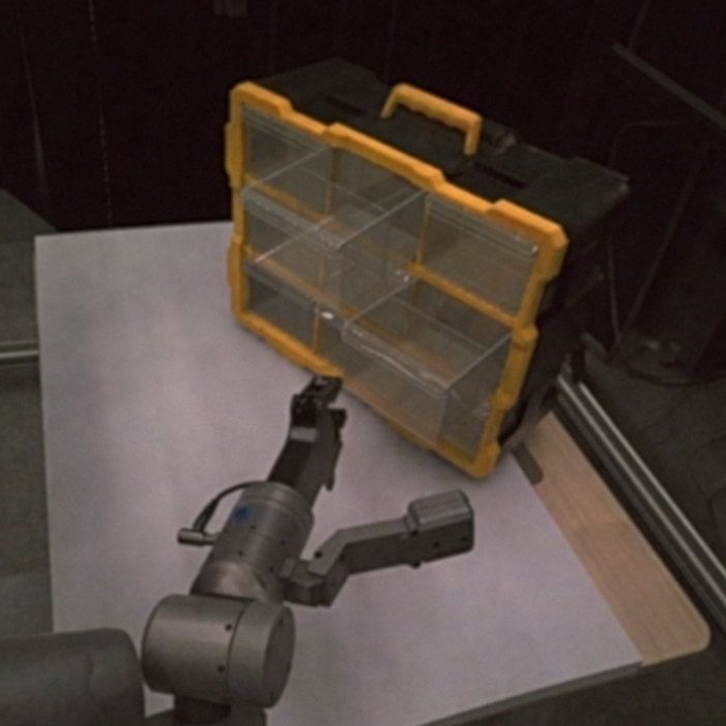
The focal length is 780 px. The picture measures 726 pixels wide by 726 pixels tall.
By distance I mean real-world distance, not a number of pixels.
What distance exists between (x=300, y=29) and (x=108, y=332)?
1.30 m

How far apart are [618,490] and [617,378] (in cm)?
42.9

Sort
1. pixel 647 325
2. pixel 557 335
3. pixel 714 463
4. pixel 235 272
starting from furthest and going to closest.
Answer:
pixel 647 325 > pixel 714 463 > pixel 235 272 > pixel 557 335

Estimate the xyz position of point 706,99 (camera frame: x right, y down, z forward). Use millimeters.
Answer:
(816, -625, 1840)

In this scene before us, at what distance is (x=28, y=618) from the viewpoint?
1.18 metres

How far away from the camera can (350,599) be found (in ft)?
2.34

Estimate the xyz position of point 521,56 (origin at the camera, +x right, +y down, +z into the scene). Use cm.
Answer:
(46.0, -89.1, 225.2)

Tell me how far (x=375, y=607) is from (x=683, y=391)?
1.73m

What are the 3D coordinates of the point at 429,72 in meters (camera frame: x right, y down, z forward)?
(0.186, -0.812, 2.170)

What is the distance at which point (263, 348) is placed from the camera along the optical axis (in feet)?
3.19

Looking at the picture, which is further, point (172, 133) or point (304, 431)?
point (172, 133)

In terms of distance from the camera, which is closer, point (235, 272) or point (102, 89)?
point (235, 272)

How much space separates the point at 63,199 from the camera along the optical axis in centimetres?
230.8

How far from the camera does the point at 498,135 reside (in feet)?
2.55

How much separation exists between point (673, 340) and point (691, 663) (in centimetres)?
97.9

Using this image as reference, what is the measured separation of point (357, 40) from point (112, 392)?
4.931 ft

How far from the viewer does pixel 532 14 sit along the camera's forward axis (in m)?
2.18

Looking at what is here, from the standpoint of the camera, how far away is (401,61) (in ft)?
6.98

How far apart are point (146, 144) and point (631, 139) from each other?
4.193 ft

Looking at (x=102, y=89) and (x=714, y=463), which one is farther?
(x=714, y=463)

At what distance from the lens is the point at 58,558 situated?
28.05 inches

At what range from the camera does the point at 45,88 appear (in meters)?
2.11

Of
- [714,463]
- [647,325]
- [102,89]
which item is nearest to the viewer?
[102,89]
